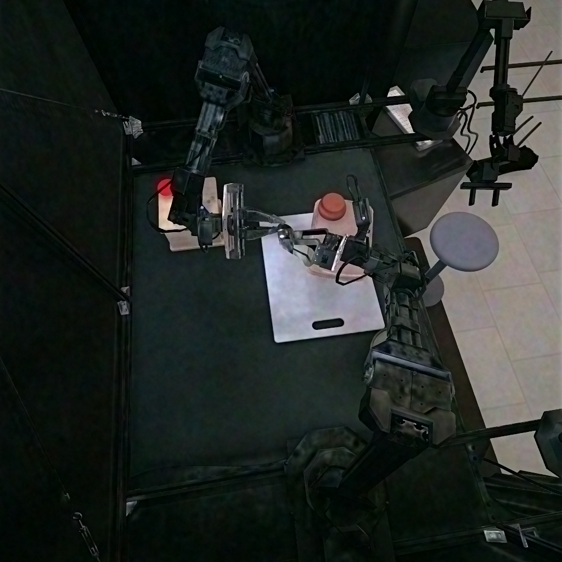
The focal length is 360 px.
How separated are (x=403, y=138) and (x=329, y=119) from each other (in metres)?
0.24

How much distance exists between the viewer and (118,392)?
2.732 feet

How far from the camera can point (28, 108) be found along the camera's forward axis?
61.8cm

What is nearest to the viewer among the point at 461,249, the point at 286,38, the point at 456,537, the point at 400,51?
the point at 456,537

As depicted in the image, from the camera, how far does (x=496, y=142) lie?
79.1 centimetres

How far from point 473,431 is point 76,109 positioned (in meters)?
1.14

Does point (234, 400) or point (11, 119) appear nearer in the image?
point (11, 119)

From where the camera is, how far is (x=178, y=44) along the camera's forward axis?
942 mm

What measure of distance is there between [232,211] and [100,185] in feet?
1.31

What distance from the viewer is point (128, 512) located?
72.3cm

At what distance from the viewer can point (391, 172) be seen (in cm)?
140.8

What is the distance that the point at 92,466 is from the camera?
666 millimetres

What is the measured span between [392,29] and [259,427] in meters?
1.13

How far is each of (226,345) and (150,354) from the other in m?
0.18

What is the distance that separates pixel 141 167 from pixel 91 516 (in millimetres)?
882

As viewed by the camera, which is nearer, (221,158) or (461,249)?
(221,158)

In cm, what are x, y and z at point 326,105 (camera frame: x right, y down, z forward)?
(15.0, -57.7, 117.6)

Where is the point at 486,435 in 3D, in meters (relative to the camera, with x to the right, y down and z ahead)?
(0.449, 0.338, 0.783)

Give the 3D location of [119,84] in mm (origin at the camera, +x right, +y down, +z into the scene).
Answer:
(-459, -559, 1021)

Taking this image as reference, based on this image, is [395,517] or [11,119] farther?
[395,517]

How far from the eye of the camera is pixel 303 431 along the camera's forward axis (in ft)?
2.63

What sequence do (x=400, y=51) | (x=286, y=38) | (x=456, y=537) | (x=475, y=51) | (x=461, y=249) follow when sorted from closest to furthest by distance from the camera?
1. (x=456, y=537)
2. (x=475, y=51)
3. (x=286, y=38)
4. (x=400, y=51)
5. (x=461, y=249)

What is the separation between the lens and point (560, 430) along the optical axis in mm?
758
